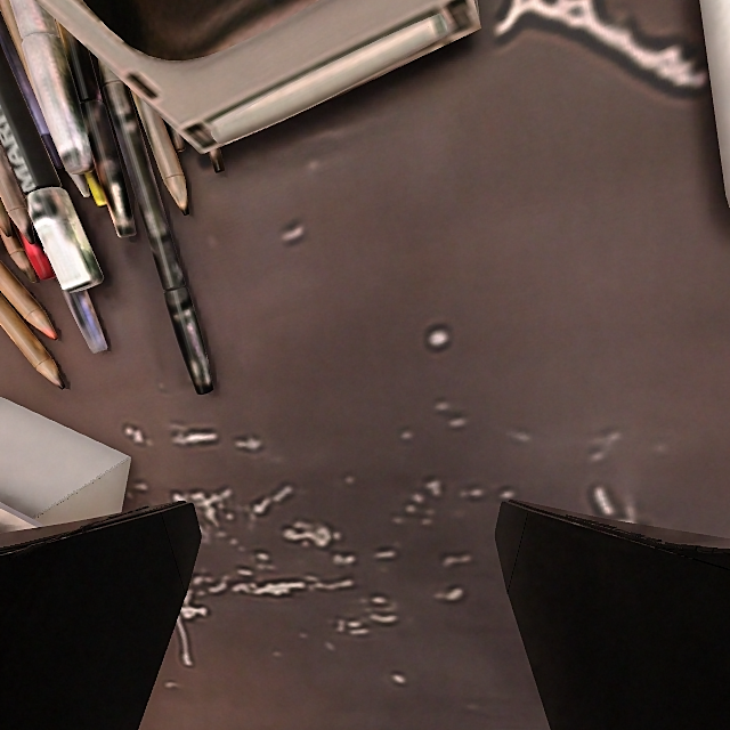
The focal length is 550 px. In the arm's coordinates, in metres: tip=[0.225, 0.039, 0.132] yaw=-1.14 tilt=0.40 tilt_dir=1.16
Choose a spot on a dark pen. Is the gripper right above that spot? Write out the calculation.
Dark pen: at (113, 169)
Going straight down, the gripper lands at: (427, 365)
Error right in the picture ≈ -0.130 m
Error up in the picture ≈ 0.075 m
Picture right, in the arm's axes = (cos(yaw), sin(yaw)) = (cos(-1.14), sin(-1.14)) = (0.418, -0.909)
Picture up, in the arm's axes = (-sin(yaw), cos(yaw)) = (0.909, 0.418)
Move = error right × picture right + error up × picture up = -0.130 × (0.418, -0.909) + 0.075 × (0.909, 0.418) = (0.014, 0.150) m
New position = tip + move = (0.225, 0.039) + (0.014, 0.150) = (0.239, 0.189) m
Length of the move = √(0.014² + 0.150²) = 0.151 m
Lined up (within 0.02 m)? 0.151 ≥ 0.02, so no
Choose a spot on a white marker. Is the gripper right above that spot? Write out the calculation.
White marker: at (38, 55)
Going straight down, the gripper lands at: (427, 365)
Error right in the picture ≈ -0.150 m
Error up in the picture ≈ 0.115 m
Picture right, in the arm's axes = (cos(yaw), sin(yaw)) = (cos(-1.14), sin(-1.14)) = (0.418, -0.909)
Picture up, in the arm's axes = (-sin(yaw), cos(yaw)) = (0.909, 0.418)
Move = error right × picture right + error up × picture up = -0.150 × (0.418, -0.909) + 0.115 × (0.909, 0.418) = (0.042, 0.184) m
New position = tip + move = (0.225, 0.039) + (0.042, 0.184) = (0.267, 0.223) m
Length of the move = √(0.042² + 0.184²) = 0.189 m
Lined up (within 0.02 m)? 0.189 ≥ 0.02, so no
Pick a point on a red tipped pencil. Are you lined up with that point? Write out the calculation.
Red tipped pencil: at (19, 301)
Going straight down, the gripper lands at: (427, 365)
Error right in the picture ≈ -0.189 m
Error up in the picture ≈ 0.018 m
Picture right, in the arm's axes = (cos(yaw), sin(yaw)) = (cos(-1.14), sin(-1.14)) = (0.418, -0.909)
Picture up, in the arm's axes = (-sin(yaw), cos(yaw)) = (0.909, 0.418)
Move = error right × picture right + error up × picture up = -0.189 × (0.418, -0.909) + 0.018 × (0.909, 0.418) = (-0.063, 0.179) m
New position = tip + move = (0.225, 0.039) + (-0.063, 0.179) = (0.162, 0.218) m
Length of the move = √((-0.063)² + 0.179²) = 0.190 m
Lined up (within 0.02 m)? 0.190 ≥ 0.02, so no
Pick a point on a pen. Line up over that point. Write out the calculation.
Pen: at (191, 340)
Going straight down, the gripper lands at: (427, 365)
Error right in the picture ≈ -0.100 m
Error up in the picture ≈ 0.006 m
Picture right, in the arm's axes = (cos(yaw), sin(yaw)) = (cos(-1.14), sin(-1.14)) = (0.418, -0.909)
Picture up, in the arm's axes = (-sin(yaw), cos(yaw)) = (0.909, 0.418)
Move = error right × picture right + error up × picture up = -0.100 × (0.418, -0.909) + 0.006 × (0.909, 0.418) = (-0.036, 0.093) m
New position = tip + move = (0.225, 0.039) + (-0.036, 0.093) = (0.189, 0.132) m
Length of the move = √((-0.036)² + 0.093²) = 0.100 m
Lined up to begin with (within 0.02 m)? 0.100 ≥ 0.02, so no
